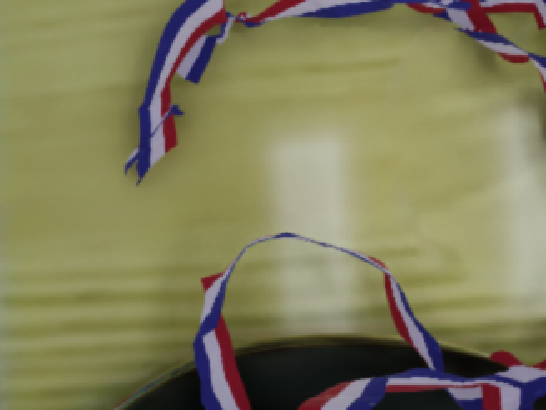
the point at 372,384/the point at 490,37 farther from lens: the point at 490,37
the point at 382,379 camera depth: 10cm
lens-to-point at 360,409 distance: 9cm
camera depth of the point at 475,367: 12cm
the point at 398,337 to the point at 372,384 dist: 4cm
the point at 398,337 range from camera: 13cm
